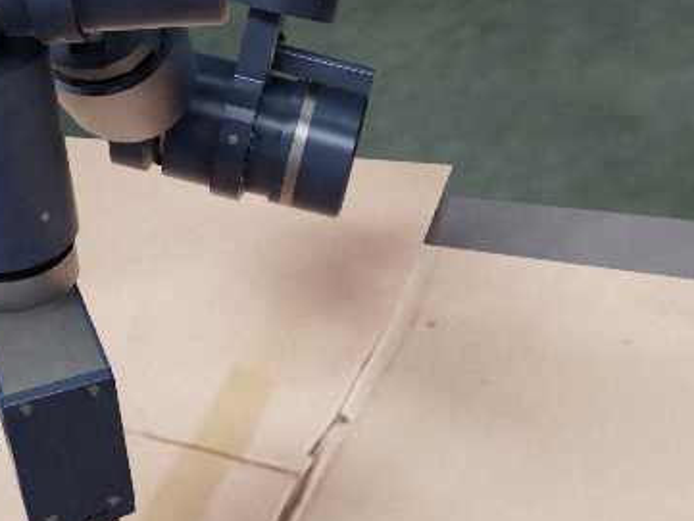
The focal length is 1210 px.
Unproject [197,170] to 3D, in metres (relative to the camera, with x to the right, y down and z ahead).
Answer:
(-0.084, -0.051, 0.674)

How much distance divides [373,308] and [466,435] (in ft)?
0.433

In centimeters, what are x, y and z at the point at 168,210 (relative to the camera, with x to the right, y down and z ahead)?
(-14.8, -4.1, 99.9)

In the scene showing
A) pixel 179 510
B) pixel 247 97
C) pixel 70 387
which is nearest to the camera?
pixel 70 387

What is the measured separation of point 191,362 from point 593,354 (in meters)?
0.289

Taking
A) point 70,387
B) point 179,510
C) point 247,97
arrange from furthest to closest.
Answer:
point 179,510
point 247,97
point 70,387

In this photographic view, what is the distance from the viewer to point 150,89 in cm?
53.2

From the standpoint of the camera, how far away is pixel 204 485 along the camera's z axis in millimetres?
781

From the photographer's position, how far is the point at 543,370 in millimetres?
749

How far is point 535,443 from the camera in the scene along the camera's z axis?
0.715 meters

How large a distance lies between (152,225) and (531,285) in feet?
1.129

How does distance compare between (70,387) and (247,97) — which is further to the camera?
(247,97)

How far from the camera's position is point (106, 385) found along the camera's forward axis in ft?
1.489

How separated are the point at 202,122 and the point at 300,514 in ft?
0.820

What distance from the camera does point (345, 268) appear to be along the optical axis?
87.2 centimetres

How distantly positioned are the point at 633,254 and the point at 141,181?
44.8 cm

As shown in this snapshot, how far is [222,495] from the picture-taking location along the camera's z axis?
2.528 feet

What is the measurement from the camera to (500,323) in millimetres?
787

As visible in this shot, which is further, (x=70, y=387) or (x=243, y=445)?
(x=243, y=445)

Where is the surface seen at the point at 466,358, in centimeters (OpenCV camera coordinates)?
(7.6, 6.3, 77.8)

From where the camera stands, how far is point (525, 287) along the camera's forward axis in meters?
0.800

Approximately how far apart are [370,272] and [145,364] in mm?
179
